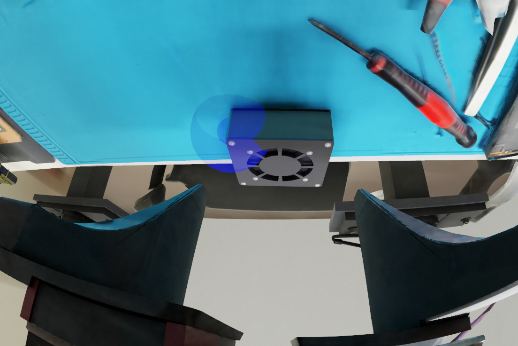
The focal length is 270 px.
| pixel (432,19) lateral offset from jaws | 6.1 centimeters to the right. |
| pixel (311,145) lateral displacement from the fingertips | 1.8 centimeters to the right. |
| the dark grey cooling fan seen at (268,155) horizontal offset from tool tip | 0.8 centimeters to the left. |
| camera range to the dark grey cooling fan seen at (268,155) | 16.7 centimeters. |
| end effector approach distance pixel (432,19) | 1.7 centimeters. |
